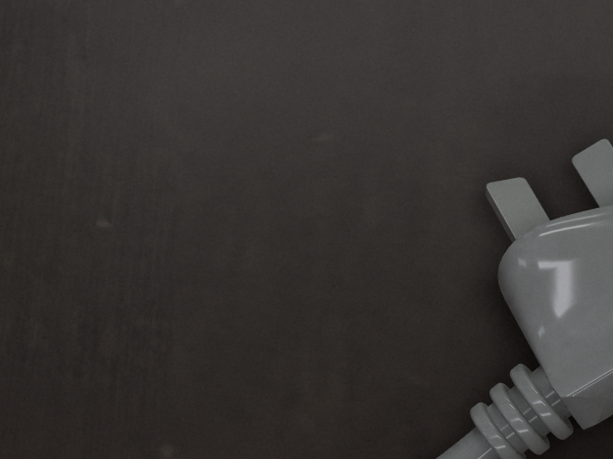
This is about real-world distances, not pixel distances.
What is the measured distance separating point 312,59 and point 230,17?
0.018 m

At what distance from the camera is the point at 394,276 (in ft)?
1.143

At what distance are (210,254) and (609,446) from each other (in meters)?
0.076

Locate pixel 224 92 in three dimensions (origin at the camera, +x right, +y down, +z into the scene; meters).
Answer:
(-0.015, -0.025, 0.366)

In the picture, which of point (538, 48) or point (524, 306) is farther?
point (538, 48)

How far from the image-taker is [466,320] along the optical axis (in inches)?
13.54

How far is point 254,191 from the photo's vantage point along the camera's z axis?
1.173ft

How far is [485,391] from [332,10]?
0.078 meters

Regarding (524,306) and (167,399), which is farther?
(167,399)

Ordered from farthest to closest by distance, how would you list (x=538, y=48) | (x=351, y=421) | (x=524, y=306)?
(x=538, y=48), (x=351, y=421), (x=524, y=306)

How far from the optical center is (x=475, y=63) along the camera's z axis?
0.363 meters

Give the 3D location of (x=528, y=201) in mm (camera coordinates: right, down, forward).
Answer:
(36, -5, 330)

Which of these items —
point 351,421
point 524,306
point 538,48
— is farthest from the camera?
point 538,48

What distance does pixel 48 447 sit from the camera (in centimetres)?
34.3

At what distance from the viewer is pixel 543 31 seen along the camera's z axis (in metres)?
0.364

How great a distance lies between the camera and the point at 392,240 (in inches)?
13.82

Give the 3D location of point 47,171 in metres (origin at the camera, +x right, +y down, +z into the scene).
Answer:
(-0.046, -0.010, 0.364)

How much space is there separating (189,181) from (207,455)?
0.050 m

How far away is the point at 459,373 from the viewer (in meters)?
0.340

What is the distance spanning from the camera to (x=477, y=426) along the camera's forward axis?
1.027 ft

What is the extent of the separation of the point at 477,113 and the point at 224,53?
0.048m

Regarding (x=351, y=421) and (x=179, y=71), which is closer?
(x=351, y=421)

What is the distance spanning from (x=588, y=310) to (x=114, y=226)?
91mm
